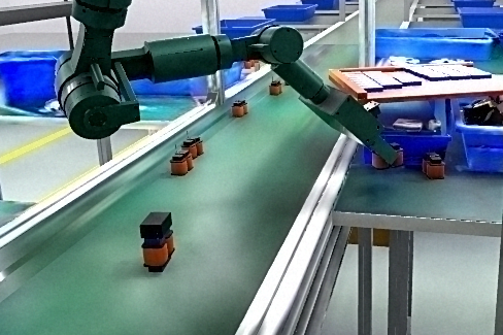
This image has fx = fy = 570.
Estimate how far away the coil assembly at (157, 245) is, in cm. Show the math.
Real size ~ 8.0 cm
Edges: (154, 212), (160, 272)
Apparent size = sqrt((160 - 154)**2 + (272 - 212)**2) = 60 px
Distance from the camera = focal length * real size / apparent size = 570 * 8.0 / 60 = 76.0 cm
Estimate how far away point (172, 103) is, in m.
1.722
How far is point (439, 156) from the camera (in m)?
1.119
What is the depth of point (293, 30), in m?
0.806
